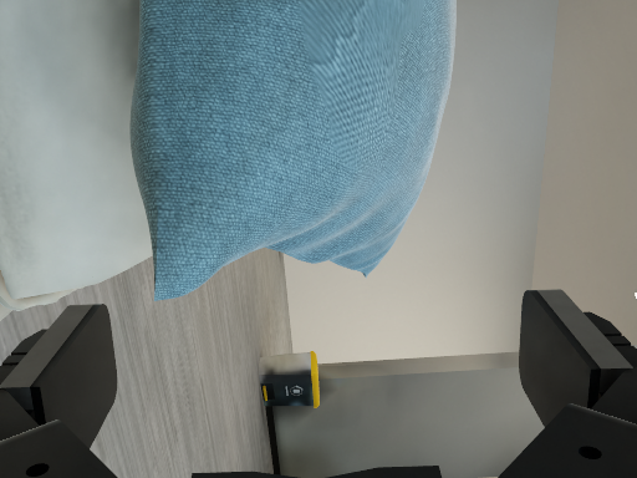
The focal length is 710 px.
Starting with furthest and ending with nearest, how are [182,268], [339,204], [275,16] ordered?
[339,204] > [275,16] > [182,268]

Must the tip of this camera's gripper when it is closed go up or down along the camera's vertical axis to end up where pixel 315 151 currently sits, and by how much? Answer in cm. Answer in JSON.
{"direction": "up", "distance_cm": 5.5}

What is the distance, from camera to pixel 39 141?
36.9 centimetres

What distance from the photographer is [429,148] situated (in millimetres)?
429

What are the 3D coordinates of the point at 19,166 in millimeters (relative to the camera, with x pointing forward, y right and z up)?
(373, -156, 38)

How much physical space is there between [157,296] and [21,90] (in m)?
0.173

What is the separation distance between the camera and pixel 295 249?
396mm

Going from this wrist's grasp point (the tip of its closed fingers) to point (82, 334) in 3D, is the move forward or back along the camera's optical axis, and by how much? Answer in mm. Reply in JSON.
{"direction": "back", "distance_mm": 24}

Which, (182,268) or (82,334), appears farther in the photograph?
(182,268)

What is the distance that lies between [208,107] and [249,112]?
0.015 m

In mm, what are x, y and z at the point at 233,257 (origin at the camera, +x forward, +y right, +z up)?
(276, -33, -7)

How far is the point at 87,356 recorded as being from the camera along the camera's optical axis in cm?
13.3

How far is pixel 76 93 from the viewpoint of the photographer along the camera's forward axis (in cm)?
36.5

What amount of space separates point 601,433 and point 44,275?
14.98 inches

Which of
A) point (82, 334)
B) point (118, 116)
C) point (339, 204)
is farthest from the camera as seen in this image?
point (118, 116)

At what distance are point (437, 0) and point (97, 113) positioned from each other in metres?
0.186

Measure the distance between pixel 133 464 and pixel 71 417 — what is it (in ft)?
6.556

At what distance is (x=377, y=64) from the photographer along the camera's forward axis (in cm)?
30.8

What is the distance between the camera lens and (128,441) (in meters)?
1.941

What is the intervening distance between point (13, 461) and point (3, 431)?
0.017 metres

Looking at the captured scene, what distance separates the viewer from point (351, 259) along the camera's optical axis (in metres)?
0.539

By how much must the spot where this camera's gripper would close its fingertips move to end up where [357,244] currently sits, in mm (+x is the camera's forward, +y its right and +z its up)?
(320, 27, 15)

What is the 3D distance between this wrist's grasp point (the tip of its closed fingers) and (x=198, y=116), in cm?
13.3

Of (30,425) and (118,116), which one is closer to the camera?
(30,425)

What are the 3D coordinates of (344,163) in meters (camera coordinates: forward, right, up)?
(0.306, 0.011, 0.032)

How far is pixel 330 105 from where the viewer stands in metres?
0.289
